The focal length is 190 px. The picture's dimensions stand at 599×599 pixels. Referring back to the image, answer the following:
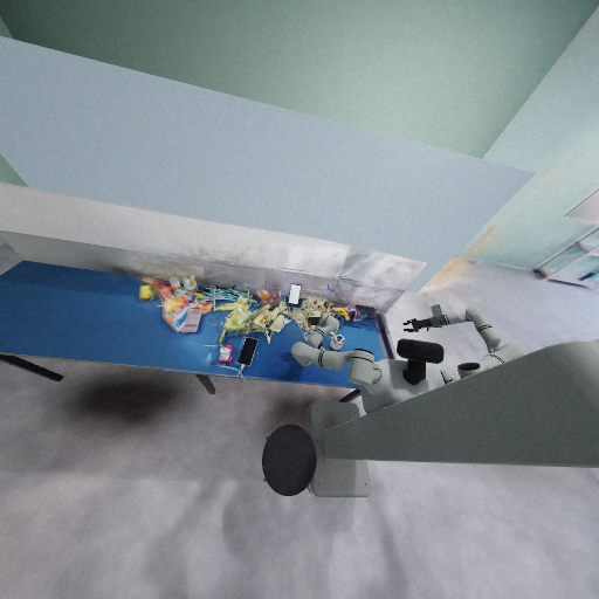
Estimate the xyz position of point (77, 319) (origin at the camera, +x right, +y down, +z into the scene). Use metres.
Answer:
(-1.253, 0.116, 1.069)

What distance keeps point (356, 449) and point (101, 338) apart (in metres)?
1.430

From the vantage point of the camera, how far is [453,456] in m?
0.438

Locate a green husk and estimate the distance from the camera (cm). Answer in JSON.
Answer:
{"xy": [239, 317], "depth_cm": 122.5}

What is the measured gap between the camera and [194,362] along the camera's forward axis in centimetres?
103.8

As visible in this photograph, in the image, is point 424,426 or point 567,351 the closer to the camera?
point 567,351

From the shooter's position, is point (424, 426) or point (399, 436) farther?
point (399, 436)

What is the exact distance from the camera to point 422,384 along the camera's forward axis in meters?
0.734

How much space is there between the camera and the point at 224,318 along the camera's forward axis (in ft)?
4.056

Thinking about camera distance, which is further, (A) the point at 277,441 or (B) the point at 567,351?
(A) the point at 277,441

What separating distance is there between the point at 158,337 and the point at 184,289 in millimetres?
350

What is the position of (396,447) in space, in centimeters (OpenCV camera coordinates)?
(31.8, 48.7, 62.2)

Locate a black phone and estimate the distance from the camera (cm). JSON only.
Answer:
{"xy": [249, 350], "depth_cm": 112.1}

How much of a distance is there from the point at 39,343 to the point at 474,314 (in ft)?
7.163

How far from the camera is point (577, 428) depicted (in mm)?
273

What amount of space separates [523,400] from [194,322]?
1340 mm

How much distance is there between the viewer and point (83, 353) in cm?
96.8

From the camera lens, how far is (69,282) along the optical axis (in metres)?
1.204

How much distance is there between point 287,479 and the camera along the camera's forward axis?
103.5cm
